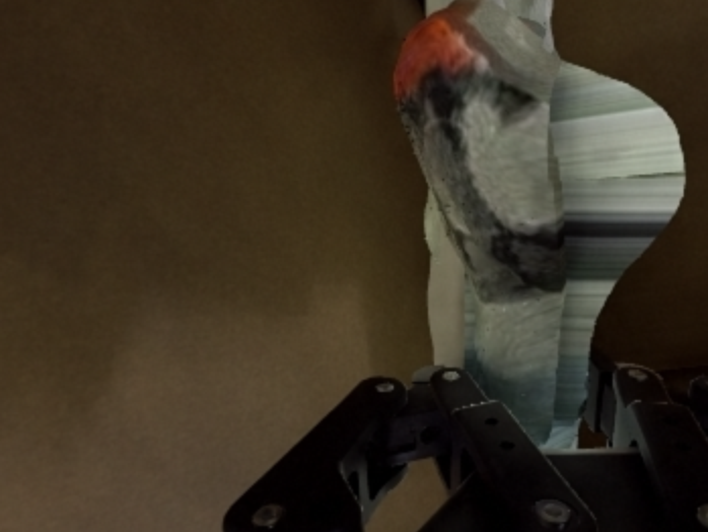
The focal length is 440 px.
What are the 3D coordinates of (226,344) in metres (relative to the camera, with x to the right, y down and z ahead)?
(-0.042, 0.029, 0.165)

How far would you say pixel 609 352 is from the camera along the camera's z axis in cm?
31.4

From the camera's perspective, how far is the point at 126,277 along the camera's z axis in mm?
154

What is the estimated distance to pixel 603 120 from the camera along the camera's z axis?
105 millimetres

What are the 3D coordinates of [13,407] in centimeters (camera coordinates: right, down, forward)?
(-9.3, 4.1, 14.1)

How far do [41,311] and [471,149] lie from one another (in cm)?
13.1

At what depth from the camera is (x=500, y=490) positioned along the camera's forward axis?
0.232 ft

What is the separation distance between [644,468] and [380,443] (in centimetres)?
6.3

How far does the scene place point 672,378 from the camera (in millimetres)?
291

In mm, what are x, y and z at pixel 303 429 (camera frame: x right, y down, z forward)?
(-17, 65, 175)

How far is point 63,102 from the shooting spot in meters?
0.15

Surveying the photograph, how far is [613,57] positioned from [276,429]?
0.26 m

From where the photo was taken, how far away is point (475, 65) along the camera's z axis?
92 millimetres

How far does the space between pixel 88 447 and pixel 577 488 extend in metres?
0.14

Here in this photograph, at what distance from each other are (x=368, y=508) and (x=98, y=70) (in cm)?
15.3

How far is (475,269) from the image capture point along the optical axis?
0.11 m

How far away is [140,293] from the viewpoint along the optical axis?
0.509 ft
